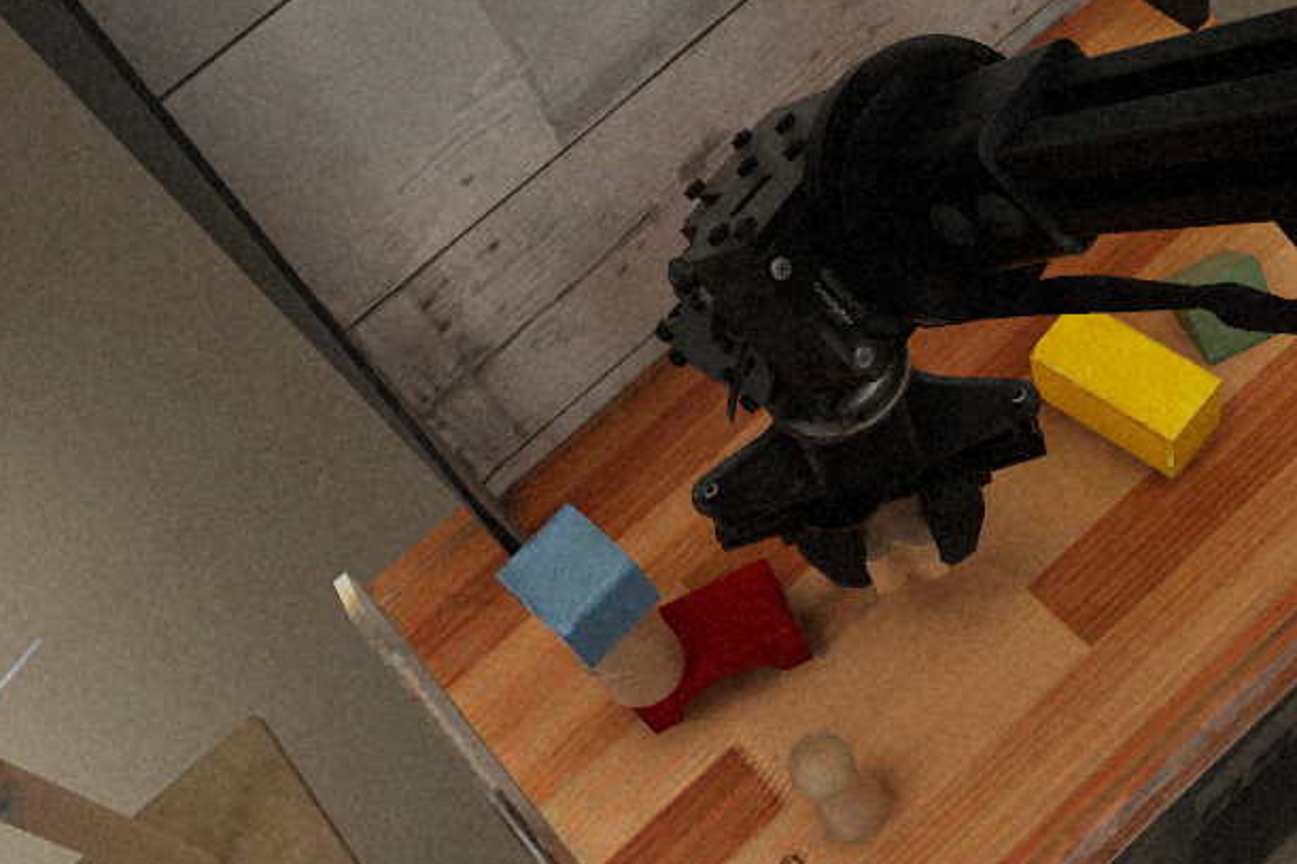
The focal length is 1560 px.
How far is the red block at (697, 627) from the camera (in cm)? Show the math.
True size ~ 3.1 cm
Edges: (682, 596), (722, 678)
Size in the image = sqrt((722 - 682)**2 + (678 - 596)**2) = 91 px
Distance from the camera = focal length * true size / size in the image = 1560 * 3.1 / 91 = 53.1 cm
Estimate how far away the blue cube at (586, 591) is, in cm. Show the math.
True size ~ 3.9 cm
Edges: (532, 537), (628, 632)
Size in the image = sqrt((628 - 532)**2 + (632 - 537)**2) = 135 px
Distance from the camera = focal length * true size / size in the image = 1560 * 3.9 / 135 = 45.1 cm
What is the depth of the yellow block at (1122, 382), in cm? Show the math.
True size ~ 6.5 cm
Edges: (1044, 333), (1207, 435)
Size in the image = sqrt((1207 - 1044)**2 + (435 - 333)**2) = 192 px
Distance from the camera = focal length * true size / size in the image = 1560 * 6.5 / 192 = 52.8 cm
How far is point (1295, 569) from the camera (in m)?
0.51
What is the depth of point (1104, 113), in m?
0.21
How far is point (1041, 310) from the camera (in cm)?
31.5
